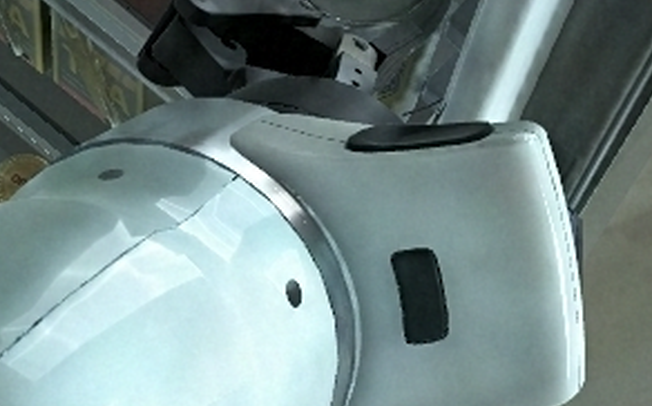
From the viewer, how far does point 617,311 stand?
2047 mm

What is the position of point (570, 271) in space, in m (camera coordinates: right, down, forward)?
(0.054, 0.015, 0.543)

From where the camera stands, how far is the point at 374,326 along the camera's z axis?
1.779 feet

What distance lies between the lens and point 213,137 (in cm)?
54.3

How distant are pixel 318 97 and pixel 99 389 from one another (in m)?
0.18

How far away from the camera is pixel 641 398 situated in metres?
2.02

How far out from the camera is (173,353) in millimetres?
467

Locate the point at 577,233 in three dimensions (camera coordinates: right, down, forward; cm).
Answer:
(7.0, 0.8, 68.7)

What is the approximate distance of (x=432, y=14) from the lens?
2.672ft

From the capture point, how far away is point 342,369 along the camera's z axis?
0.54 meters

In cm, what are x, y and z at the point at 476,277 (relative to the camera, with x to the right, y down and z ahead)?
(3.3, 1.6, 53.8)

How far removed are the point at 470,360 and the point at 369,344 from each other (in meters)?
0.02

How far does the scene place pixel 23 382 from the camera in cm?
43.5

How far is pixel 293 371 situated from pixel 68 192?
6.0 centimetres

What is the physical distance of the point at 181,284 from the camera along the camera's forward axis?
482mm
